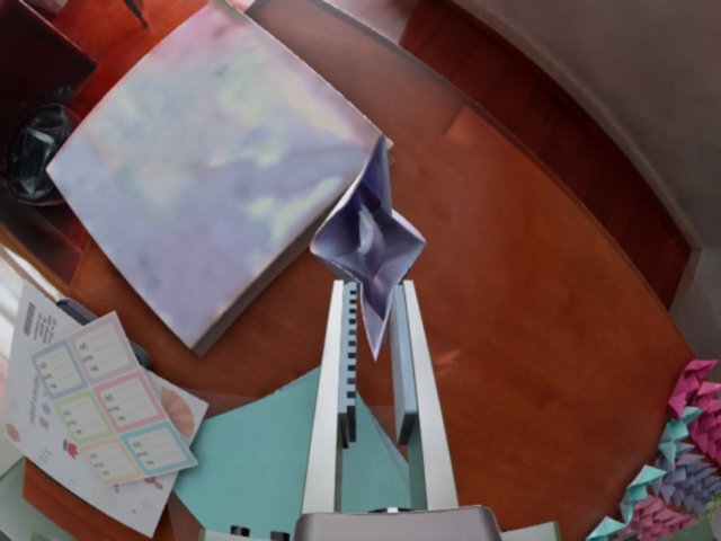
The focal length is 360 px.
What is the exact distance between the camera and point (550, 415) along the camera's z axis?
23.3 cm

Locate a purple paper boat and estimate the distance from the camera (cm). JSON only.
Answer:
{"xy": [365, 219], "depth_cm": 12.3}

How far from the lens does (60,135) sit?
683mm

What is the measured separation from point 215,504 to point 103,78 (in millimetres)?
1178

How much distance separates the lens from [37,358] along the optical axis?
0.528 feet

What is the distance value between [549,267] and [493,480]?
0.554ft

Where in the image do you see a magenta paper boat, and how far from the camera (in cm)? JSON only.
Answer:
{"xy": [675, 405], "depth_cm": 24.9}

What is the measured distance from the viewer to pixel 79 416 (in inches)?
6.63

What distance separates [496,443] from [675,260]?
1.61 m

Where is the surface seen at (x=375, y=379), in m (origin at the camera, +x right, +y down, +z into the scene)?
(0.009, 0.066, 0.208)

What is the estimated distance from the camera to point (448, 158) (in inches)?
7.90

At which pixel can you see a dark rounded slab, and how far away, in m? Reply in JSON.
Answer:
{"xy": [65, 307], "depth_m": 0.167}

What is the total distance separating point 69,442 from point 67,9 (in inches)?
57.10

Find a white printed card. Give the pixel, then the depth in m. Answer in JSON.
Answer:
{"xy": [56, 451], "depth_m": 0.169}

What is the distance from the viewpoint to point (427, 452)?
0.233ft

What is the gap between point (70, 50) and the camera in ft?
2.03

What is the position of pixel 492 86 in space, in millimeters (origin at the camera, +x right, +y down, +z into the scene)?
(412, -573, 955)

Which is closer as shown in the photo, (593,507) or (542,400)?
(542,400)

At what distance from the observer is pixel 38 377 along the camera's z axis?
16.2 centimetres

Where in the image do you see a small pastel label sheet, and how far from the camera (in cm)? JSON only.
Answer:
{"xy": [139, 427], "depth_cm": 17.6}

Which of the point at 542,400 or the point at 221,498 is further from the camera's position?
the point at 542,400

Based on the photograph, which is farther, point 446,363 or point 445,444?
point 446,363
